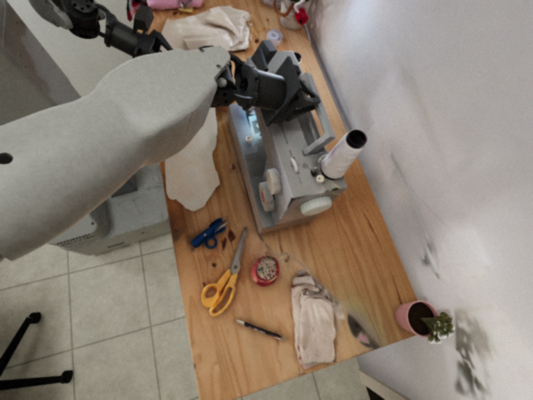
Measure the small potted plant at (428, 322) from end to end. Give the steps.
Physical size: about 14.6 cm
Endpoints: (398, 306), (451, 335)
Apparent size = sqrt((451 - 398)^2 + (335 - 306)^2) = 60 px
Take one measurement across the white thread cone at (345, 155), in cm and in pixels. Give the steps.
Physical size: about 4.1 cm
Endpoints: (334, 146), (353, 161)
Apparent size = sqrt((353 - 334)^2 + (161 - 146)^2) = 24 px
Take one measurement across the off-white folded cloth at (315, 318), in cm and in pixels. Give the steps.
Physical size: about 10.3 cm
Endpoints: (293, 321), (333, 317)
Apparent size = sqrt((333 - 293)^2 + (321 - 317)^2) = 40 px
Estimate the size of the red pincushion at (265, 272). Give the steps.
Physical size: about 8.0 cm
Endpoints: (265, 255), (265, 286)
Apparent size = 286 - 255 = 31 px
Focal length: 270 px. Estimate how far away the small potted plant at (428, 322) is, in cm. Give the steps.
Depth = focal length * physical size / apparent size = 270 * 14.6 / 60 = 65.7 cm
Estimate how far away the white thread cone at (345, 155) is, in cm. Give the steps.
Depth = focal length * physical size / apparent size = 270 * 4.1 / 24 = 46.1 cm
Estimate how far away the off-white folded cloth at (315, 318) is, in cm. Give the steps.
Depth = focal length * physical size / apparent size = 270 * 10.3 / 40 = 69.5 cm
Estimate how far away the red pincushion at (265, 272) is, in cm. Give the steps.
Depth = focal length * physical size / apparent size = 270 * 8.0 / 31 = 69.7 cm
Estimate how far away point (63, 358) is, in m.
1.280
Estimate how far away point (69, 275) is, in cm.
139.9
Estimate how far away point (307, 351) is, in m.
0.667
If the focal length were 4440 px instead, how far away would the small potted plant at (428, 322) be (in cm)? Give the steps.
Depth = focal length * physical size / apparent size = 4440 * 14.6 / 60 = 1080.4 cm
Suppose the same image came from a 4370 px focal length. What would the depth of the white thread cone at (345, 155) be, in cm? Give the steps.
Depth = focal length * physical size / apparent size = 4370 * 4.1 / 24 = 746.5 cm
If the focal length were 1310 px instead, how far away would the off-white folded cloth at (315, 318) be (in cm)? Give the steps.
Depth = focal length * physical size / apparent size = 1310 * 10.3 / 40 = 337.3 cm
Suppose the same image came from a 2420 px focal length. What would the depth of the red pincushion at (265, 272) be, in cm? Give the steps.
Depth = focal length * physical size / apparent size = 2420 * 8.0 / 31 = 624.5 cm
